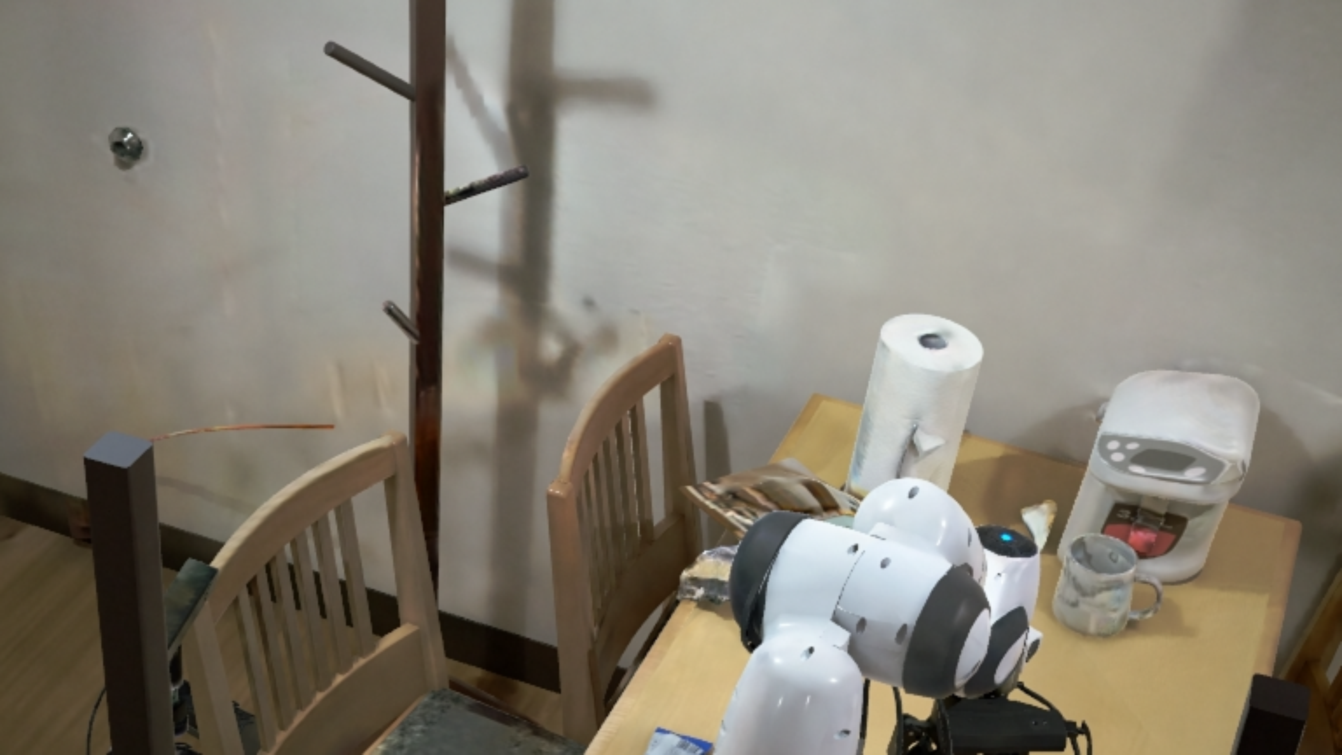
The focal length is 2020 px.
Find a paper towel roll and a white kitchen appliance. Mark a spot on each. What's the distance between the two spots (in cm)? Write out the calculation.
Paper towel roll: pixel (923, 387), depth: about 271.7 cm
White kitchen appliance: pixel (1145, 495), depth: about 273.7 cm
Offset across the image: about 33.6 cm
Depth offset = 273.7 - 271.7 = 2.0 cm
Total distance = sqrt(offset across the image^2 + depth offset^2) = sqrt(33.6^2 + 2.0^2) = 33.7 cm
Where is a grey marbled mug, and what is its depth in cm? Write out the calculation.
Position in the image: (1101, 589)
Edges: (1061, 575), (1161, 603)
Size in pixels = sqrt((1161 - 1061)^2 + (603 - 575)^2) = 104 px
True size: about 13.6 cm
Distance from the camera = focal length * true size / size in pixels = 2020 * 13.6 / 104 = 264.2 cm
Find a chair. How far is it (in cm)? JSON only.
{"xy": [586, 526], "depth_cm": 288.1}
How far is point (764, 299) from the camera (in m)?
3.123
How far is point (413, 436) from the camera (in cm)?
312.3
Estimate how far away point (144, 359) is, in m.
3.668
